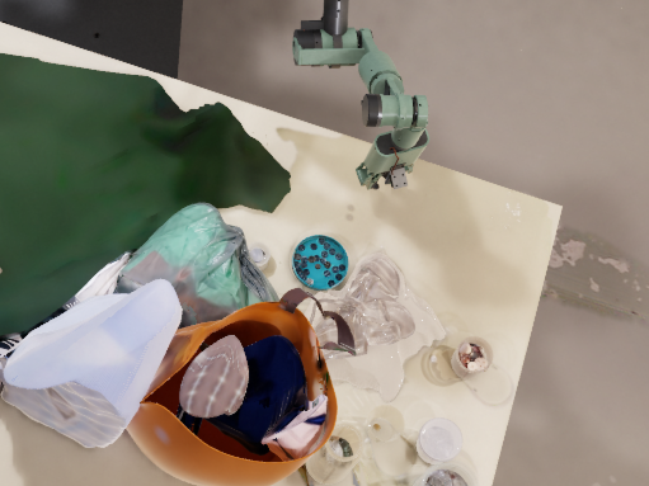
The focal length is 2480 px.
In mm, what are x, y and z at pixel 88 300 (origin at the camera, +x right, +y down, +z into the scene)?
(-405, 98, 4253)

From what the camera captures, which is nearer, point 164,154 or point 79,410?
point 79,410

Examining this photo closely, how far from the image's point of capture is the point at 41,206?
14.328ft

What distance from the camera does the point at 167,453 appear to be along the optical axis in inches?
161.80

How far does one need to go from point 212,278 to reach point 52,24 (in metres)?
0.996

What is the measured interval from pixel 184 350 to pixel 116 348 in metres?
0.149

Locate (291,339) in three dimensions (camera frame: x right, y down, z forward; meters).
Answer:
(-0.055, 0.161, 4.148)

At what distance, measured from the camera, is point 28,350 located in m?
4.027

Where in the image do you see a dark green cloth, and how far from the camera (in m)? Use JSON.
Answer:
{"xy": [135, 161], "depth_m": 4.427}

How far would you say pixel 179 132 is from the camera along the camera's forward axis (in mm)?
4458

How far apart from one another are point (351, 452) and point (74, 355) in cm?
57.5

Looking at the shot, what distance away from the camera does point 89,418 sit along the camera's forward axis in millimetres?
4115

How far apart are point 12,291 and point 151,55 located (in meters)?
0.897

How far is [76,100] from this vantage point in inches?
174.92

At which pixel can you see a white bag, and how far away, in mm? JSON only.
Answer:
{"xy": [112, 354], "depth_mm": 3949}

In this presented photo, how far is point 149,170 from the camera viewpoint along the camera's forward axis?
14.520 ft

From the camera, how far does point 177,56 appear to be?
5046 mm

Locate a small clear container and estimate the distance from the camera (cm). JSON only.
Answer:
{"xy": [394, 430], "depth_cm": 436.1}

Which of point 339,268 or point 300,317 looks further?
point 339,268
